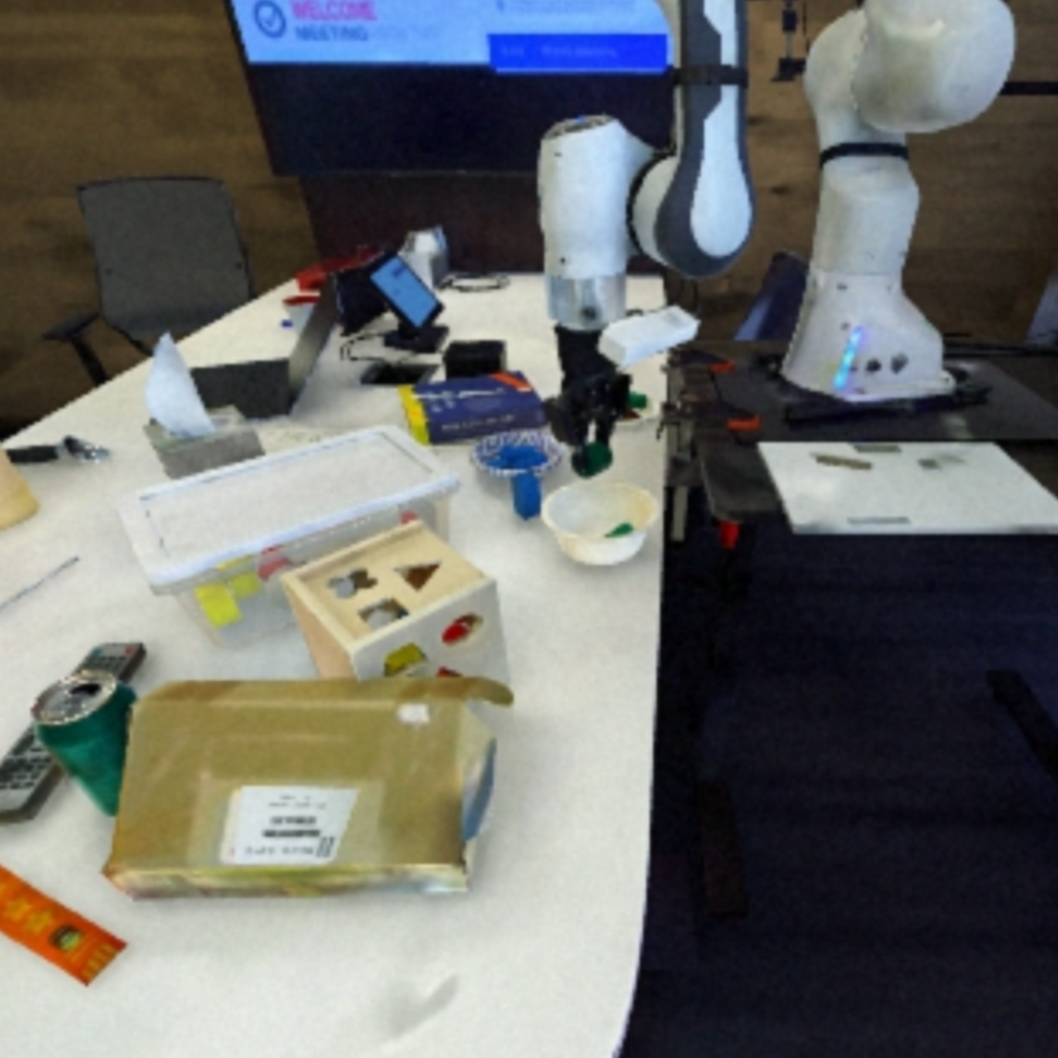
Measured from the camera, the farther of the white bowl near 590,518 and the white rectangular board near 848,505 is the white bowl.
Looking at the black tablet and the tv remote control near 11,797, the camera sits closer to the tv remote control.
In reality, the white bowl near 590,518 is 14.5 cm wide.
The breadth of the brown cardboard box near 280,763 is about 16.3 cm.
